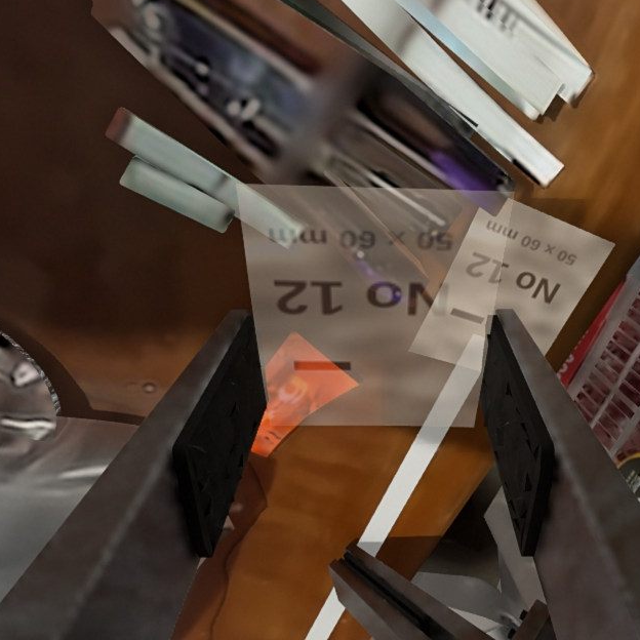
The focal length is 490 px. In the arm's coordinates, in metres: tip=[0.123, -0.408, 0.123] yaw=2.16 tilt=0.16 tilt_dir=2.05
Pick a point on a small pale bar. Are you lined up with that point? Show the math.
Small pale bar: pixel (145, 147)
Spot straight below the gripper: (353, 276)
Offset right in the image ≈ -0.054 m
Offset up in the image ≈ 0.042 m
Image right, in the arm's axes = (cos(yaw), sin(yaw)) = (cos(2.16), sin(2.16)) = (-0.556, 0.831)
Image up, in the arm's axes = (-sin(yaw), cos(yaw)) = (-0.831, -0.556)
Move = offset right * image right + offset up * image up = -0.054 * (-0.556, 0.831) + 0.042 * (-0.831, -0.556) = (-0.005, -0.068) m
Target = tip + move = (0.123, -0.408) + (-0.005, -0.068) = (0.118, -0.476) m
Distance to move = sqrt((-0.005)^2 + (-0.068)^2) = 0.068 m
Lined up (within 0.02 m)? 0.068 >= 0.02, so no
